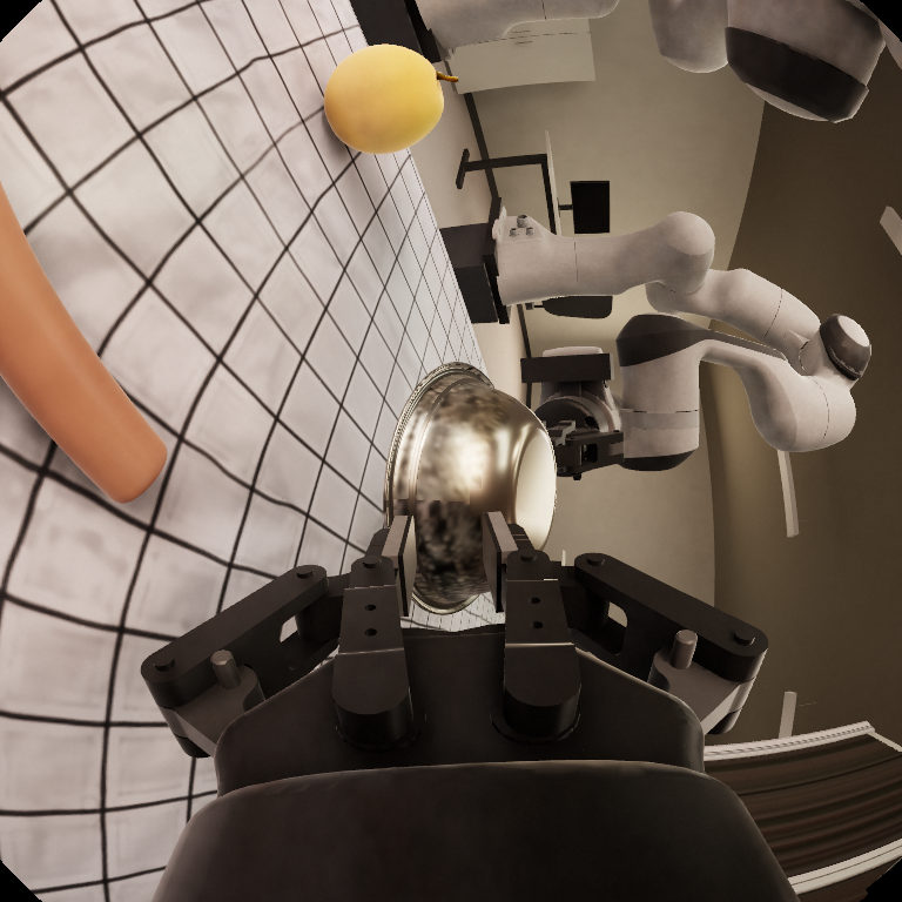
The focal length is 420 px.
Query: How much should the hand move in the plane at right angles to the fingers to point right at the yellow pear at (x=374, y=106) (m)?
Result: Left by 0.042 m, then up by 0.221 m.
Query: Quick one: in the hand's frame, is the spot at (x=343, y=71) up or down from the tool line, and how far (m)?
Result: Up by 0.250 m.
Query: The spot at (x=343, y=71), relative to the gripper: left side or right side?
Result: Left.
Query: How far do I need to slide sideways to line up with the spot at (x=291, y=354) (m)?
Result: Left by 0.081 m.
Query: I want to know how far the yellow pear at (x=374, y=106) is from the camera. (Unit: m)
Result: 0.181 m.
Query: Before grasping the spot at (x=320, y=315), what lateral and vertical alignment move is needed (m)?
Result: Left by 0.073 m, then up by 0.095 m.
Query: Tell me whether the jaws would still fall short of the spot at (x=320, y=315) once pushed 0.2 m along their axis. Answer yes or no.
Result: No.
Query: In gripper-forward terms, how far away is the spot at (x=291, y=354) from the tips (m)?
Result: 0.070 m.
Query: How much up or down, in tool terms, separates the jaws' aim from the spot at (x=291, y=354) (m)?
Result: Up by 0.072 m.
